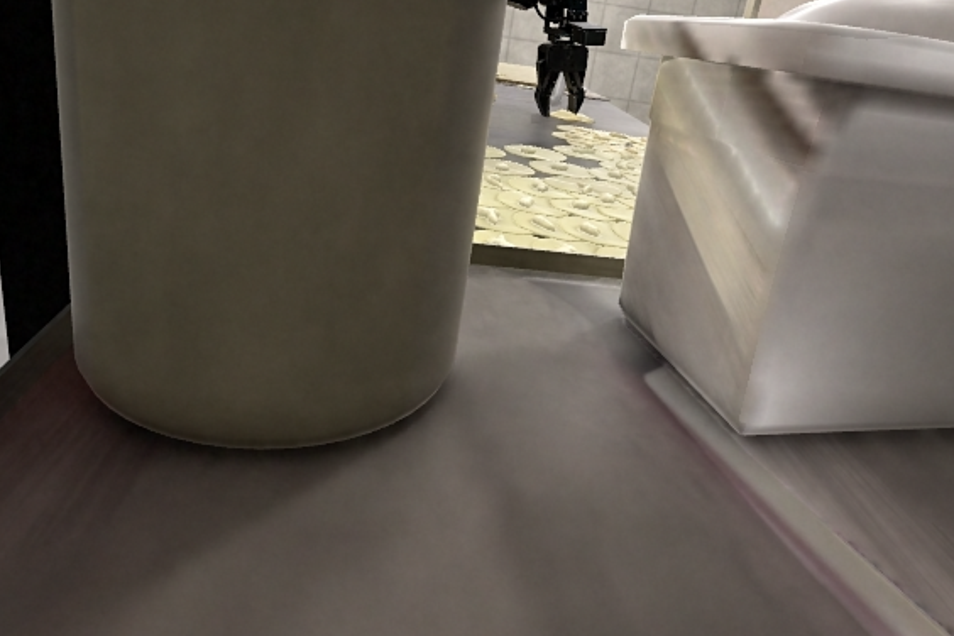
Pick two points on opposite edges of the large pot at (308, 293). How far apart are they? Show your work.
Real size ~ 16.0 cm
Edge pixels: (59, 121), (478, 202)
Apparent size = sqrt((478 - 59)**2 + (202 - 121)**2) = 427 px
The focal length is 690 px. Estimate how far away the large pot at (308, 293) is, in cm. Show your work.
Depth = focal length * real size / apparent size = 690 * 16.0 / 427 = 25.9 cm
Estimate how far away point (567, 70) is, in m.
1.27
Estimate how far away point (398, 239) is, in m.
0.26
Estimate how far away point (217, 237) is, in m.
0.24
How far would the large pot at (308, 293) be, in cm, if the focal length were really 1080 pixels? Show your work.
Depth = focal length * real size / apparent size = 1080 * 16.0 / 427 = 40.5 cm
